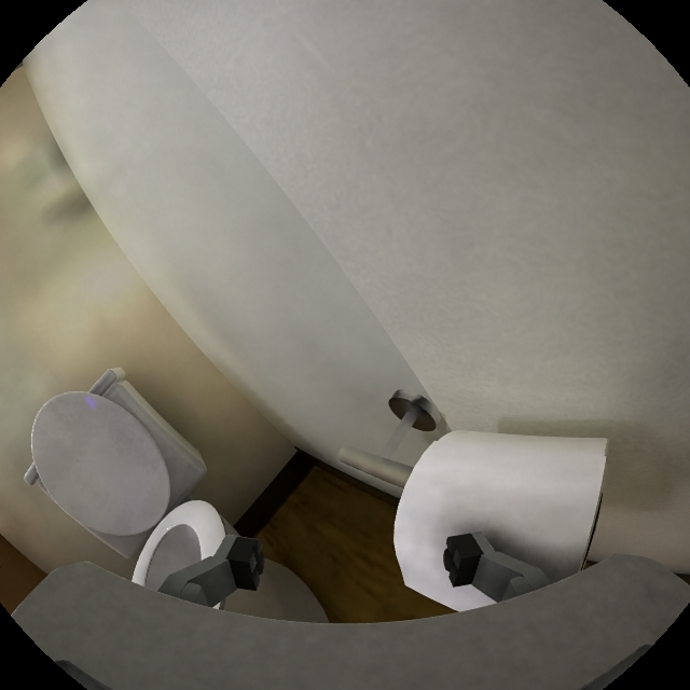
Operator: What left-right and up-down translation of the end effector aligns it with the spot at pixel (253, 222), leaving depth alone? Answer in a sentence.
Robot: Shift it 8 cm to the left and 18 cm up.
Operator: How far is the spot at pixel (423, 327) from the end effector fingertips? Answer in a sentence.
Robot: That's about 13 cm.
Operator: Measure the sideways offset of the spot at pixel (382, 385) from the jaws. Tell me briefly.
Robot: Roughly 3 cm to the right.
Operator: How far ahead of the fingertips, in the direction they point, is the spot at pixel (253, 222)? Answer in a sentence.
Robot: That'd be 12 cm.
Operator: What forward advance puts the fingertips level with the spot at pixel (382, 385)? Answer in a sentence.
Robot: It's 17 cm.
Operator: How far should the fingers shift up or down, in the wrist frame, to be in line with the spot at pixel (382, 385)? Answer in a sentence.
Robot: Move 4 cm up.
